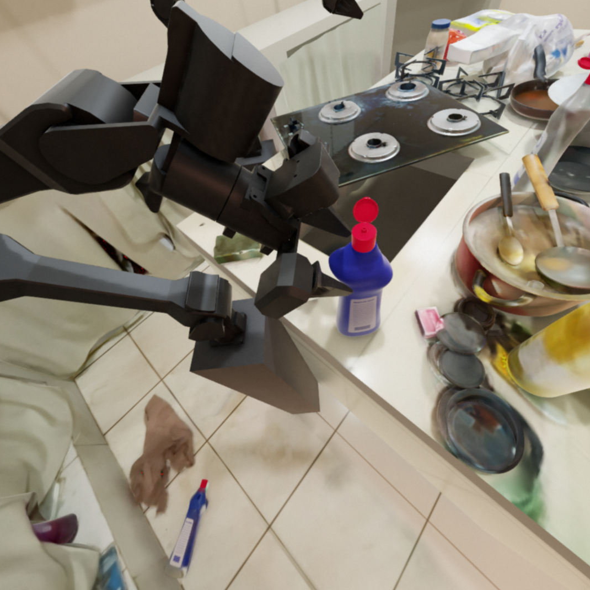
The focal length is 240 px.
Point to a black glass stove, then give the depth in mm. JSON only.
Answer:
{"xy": [437, 124], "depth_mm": 609}

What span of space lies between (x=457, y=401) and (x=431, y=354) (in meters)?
0.075

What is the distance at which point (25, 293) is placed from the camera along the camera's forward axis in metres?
0.307

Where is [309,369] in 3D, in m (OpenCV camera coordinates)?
(0.070, 0.312, 1.039)

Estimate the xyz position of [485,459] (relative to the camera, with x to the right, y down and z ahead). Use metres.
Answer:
(0.243, 0.207, 0.299)

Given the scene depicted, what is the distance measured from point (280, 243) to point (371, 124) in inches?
27.15

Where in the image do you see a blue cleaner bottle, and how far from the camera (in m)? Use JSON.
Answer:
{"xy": [361, 261], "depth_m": 0.263}

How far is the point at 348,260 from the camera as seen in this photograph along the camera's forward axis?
268 millimetres

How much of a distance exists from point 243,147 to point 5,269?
300mm

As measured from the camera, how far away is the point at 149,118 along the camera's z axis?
153 millimetres

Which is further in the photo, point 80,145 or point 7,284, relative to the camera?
point 7,284

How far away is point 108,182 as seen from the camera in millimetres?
185

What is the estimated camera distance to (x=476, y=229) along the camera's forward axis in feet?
1.338

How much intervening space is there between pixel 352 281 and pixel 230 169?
17.0 centimetres

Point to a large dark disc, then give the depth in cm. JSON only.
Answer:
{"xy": [485, 446], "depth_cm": 30.4}

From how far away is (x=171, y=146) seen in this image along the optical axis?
0.183 meters

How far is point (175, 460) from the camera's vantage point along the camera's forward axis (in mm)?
1276

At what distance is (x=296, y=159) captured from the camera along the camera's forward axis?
205 millimetres

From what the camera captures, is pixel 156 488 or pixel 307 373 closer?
pixel 307 373

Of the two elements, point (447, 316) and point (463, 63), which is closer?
point (447, 316)
